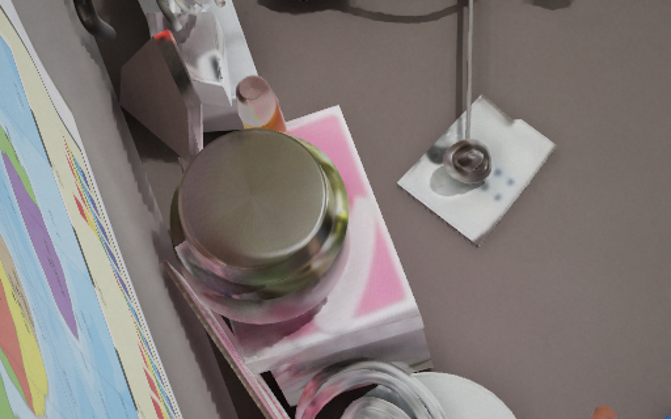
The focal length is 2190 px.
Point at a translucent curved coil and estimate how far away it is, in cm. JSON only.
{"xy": [308, 400], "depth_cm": 87.3}
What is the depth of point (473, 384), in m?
0.874
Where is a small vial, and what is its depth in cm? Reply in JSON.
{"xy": [269, 115], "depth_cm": 84.9}
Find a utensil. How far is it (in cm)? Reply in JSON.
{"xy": [458, 163], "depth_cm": 93.3}
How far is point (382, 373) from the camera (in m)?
0.867
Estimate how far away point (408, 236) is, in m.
0.941
